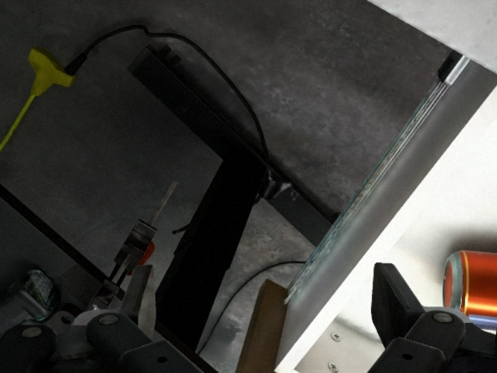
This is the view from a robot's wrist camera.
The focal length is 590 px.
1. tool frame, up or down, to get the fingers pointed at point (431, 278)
Down
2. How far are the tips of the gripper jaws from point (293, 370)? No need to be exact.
34 centimeters
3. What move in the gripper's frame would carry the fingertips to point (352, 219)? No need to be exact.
10 centimeters to the right; 9 centimeters down; 31 centimeters forward
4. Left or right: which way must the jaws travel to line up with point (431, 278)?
Right
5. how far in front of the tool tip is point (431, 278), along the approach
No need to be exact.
31 centimeters
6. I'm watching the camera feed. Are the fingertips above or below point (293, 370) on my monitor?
Above
